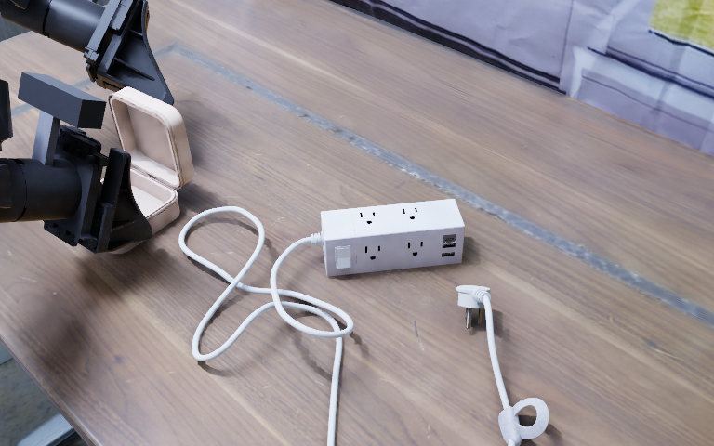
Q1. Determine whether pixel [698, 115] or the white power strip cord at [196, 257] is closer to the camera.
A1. the white power strip cord at [196, 257]

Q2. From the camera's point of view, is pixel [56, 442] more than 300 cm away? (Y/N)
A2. N

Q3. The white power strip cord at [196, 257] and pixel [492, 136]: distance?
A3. 41.2 cm

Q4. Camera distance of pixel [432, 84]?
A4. 108.1 cm

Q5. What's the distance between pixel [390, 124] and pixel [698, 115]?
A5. 37.5 cm

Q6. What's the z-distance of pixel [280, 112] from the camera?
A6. 103.0 cm

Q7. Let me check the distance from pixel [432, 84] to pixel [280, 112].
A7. 22.1 cm

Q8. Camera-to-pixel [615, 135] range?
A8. 97.2 cm

